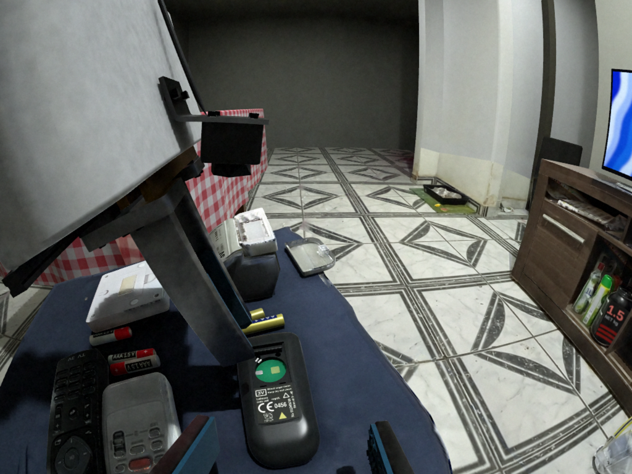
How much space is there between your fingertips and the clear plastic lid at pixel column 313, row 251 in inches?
9.0 in, roughly.
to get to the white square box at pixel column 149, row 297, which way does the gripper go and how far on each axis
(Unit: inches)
Move the gripper 5.3 in left, 1.7 in up and 4.5 in forward.
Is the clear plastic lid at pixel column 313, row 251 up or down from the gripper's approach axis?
In the gripper's own frame, pointing straight at the clear plastic lid at pixel column 313, row 251 requires the gripper to move up.
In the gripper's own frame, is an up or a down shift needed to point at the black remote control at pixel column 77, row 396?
To aim directly at the black remote control at pixel column 77, row 396, the end effector must shift, in its own frame, down.
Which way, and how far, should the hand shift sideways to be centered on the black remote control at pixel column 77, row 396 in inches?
Estimate: 5.9 in left.
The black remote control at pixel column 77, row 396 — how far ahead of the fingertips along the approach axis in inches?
1.0 in from the fingertips.
